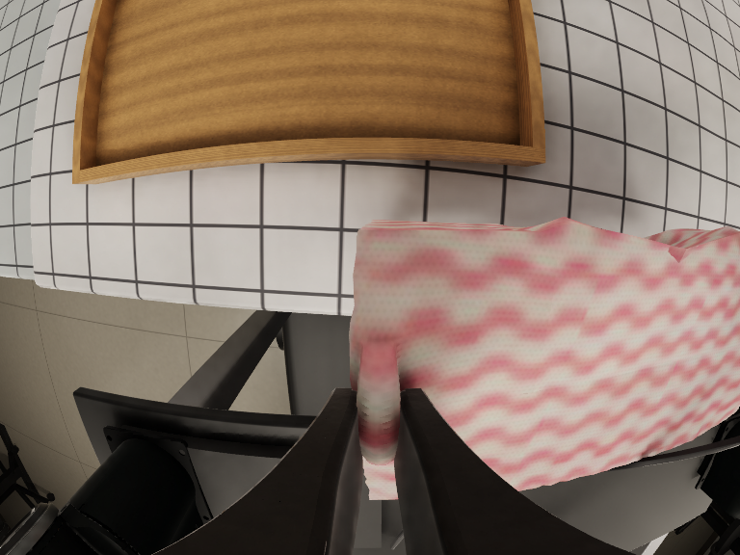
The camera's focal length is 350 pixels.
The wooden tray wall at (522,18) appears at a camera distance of 15.0 centimeters.
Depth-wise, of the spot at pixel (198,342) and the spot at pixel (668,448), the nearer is the spot at pixel (668,448).
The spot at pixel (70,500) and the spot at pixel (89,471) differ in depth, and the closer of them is the spot at pixel (70,500).
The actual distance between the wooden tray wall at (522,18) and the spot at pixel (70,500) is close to 39.1 centimeters.
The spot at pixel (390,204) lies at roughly 19.7 centimeters from the camera.
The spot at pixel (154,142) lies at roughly 17.9 centimeters from the camera.
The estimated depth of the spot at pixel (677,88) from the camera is 17.6 centimeters.
